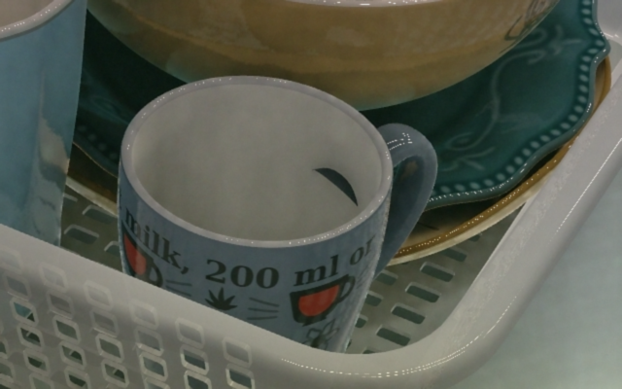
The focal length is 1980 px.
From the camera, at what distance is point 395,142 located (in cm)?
53.5

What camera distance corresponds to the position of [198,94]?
52.2cm

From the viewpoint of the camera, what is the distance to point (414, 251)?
57.2cm

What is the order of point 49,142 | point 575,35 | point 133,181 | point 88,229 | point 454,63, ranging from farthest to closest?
point 575,35 > point 88,229 > point 454,63 > point 49,142 > point 133,181

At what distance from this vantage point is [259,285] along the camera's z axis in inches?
18.94

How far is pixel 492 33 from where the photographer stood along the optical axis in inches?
22.06

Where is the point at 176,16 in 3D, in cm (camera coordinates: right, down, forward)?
(-3.7, -4.9, 54.5)

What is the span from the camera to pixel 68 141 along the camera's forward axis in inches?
21.23

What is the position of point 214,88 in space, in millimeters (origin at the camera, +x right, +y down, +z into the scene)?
(-26, -28, 523)

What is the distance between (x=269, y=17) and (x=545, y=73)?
0.443 feet

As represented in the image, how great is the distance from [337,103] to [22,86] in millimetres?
82

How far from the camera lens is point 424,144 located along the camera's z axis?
0.541m

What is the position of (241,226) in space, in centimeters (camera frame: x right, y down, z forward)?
(-1.9, 0.9, 55.2)

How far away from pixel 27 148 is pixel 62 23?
36 millimetres

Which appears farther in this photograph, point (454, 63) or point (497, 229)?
point (497, 229)

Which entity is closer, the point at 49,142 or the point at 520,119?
the point at 49,142

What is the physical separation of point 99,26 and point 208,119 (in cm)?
12.8

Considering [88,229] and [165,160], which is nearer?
[165,160]

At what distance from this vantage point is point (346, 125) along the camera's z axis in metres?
0.521

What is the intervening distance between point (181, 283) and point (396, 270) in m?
0.132

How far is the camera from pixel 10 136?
51.1 centimetres

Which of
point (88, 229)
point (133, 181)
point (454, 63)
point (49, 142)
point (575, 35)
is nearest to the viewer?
point (133, 181)
